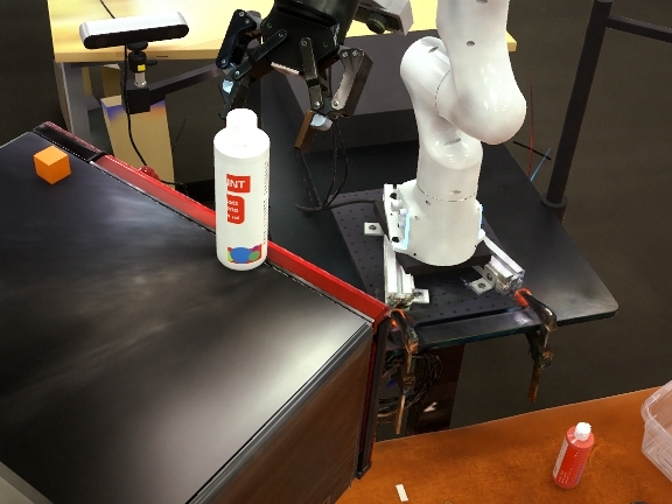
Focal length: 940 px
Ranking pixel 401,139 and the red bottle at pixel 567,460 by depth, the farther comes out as pixel 401,139.
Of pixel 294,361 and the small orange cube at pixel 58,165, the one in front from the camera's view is pixel 294,361.
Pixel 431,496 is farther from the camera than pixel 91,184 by 3ft.
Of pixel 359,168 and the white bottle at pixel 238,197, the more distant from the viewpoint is pixel 359,168.
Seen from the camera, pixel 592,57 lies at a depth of 6ft.
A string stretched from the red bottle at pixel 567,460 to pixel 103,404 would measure 4ft.
